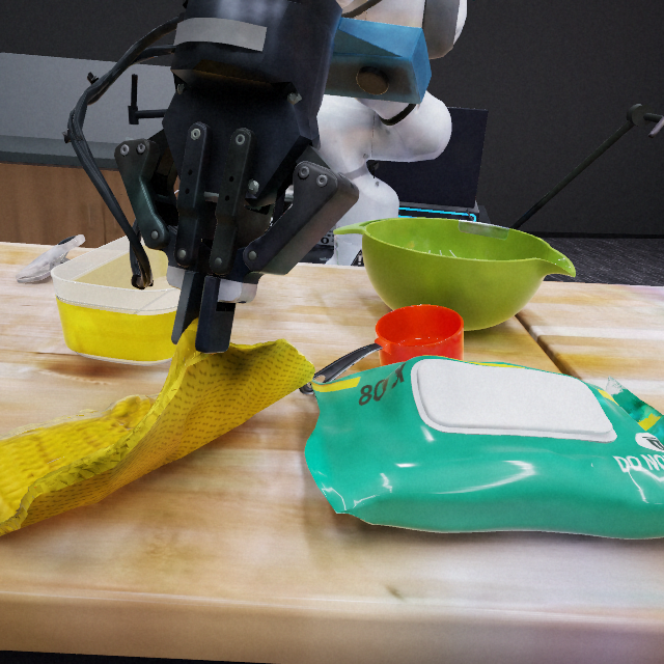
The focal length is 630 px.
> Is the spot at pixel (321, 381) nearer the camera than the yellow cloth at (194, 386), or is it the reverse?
the yellow cloth at (194, 386)
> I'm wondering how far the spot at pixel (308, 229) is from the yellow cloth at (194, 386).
10.6 cm
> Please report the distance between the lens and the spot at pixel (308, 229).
28.9 cm
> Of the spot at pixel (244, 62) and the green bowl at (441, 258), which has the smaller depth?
the spot at pixel (244, 62)
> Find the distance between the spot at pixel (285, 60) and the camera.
27.7 cm
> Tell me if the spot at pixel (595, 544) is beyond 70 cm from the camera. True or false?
false
